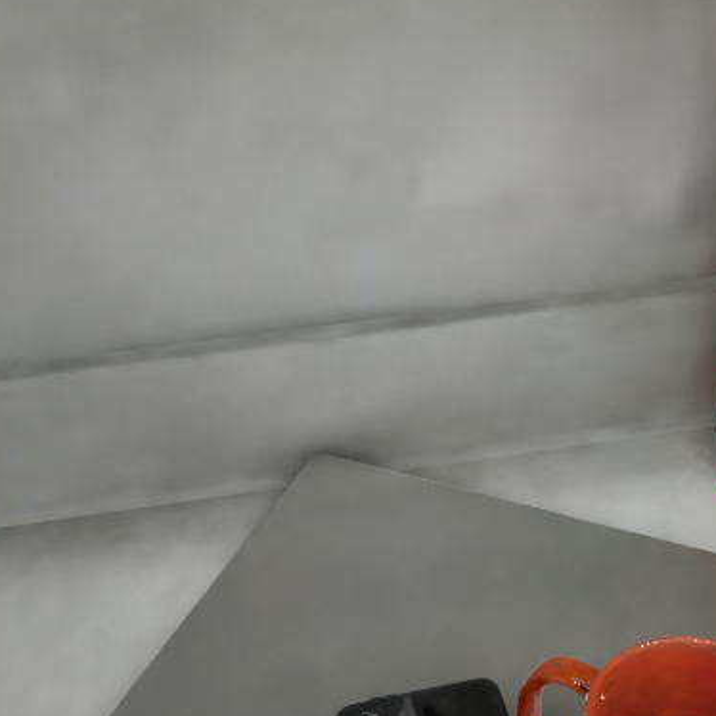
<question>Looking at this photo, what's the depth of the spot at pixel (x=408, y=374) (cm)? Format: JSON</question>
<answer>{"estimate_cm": 73.7}</answer>
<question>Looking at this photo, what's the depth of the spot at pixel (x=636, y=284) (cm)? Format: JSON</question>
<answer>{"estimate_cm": 73.6}</answer>
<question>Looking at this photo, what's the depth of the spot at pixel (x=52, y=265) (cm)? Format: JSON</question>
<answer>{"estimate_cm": 68.6}</answer>
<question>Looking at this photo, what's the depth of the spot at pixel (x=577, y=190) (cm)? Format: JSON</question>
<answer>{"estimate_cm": 69.5}</answer>
